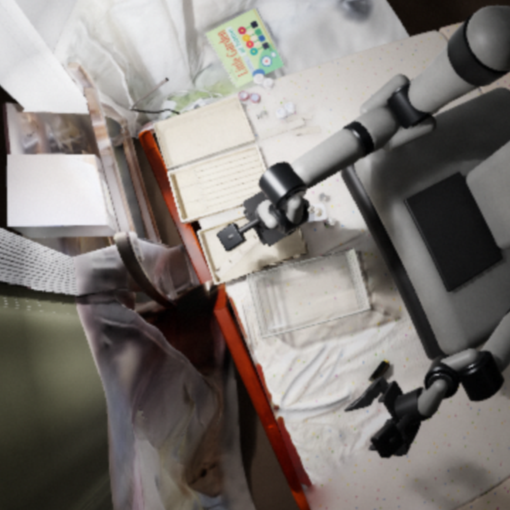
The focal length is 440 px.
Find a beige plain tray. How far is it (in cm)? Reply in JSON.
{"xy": [199, 125], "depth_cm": 106.5}
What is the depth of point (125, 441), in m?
0.808
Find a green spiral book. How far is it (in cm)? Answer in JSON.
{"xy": [252, 41], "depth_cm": 112.2}
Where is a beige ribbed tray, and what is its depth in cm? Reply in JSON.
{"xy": [193, 191], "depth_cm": 102.4}
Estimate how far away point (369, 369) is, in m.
0.897
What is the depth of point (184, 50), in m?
1.074
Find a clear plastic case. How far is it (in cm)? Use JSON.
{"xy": [337, 274], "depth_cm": 87.8}
